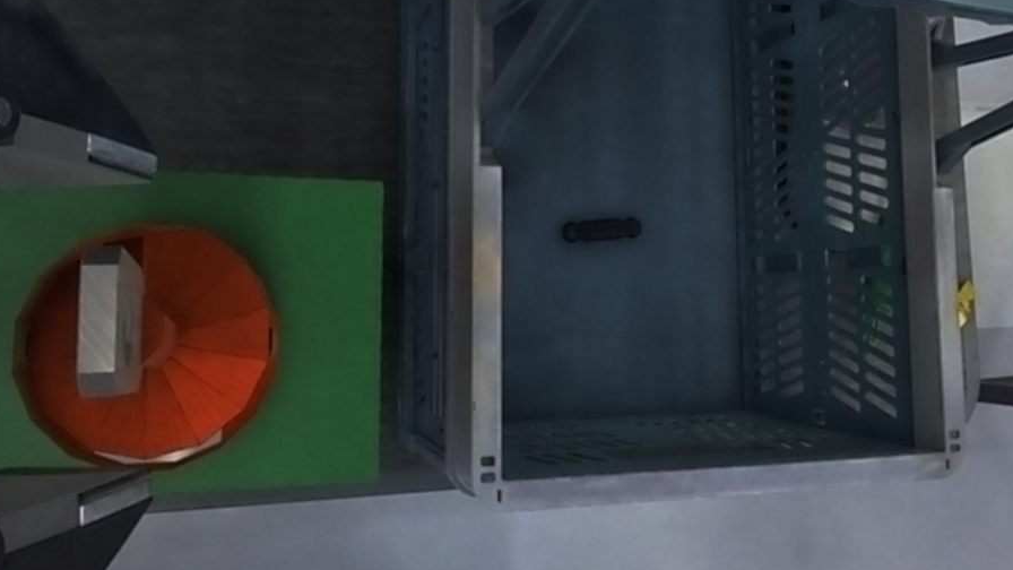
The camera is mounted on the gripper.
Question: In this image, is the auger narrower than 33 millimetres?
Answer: Nope

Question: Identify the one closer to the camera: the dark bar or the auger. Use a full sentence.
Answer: The nearer to the camera, of the dark bar and the auger, is the auger.

